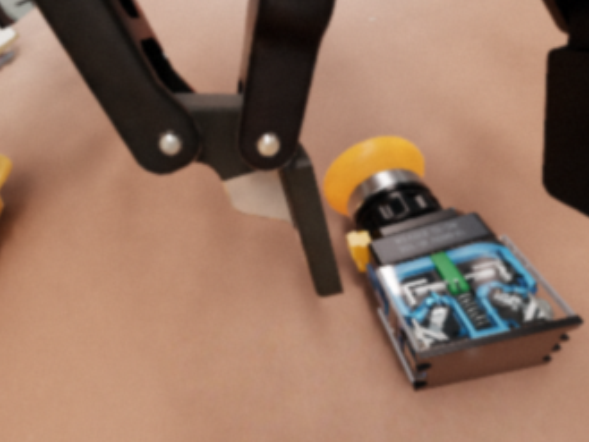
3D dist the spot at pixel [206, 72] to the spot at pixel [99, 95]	11.2 inches
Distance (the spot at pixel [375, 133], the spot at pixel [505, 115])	2.2 inches
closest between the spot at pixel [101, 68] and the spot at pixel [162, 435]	the spot at pixel [101, 68]
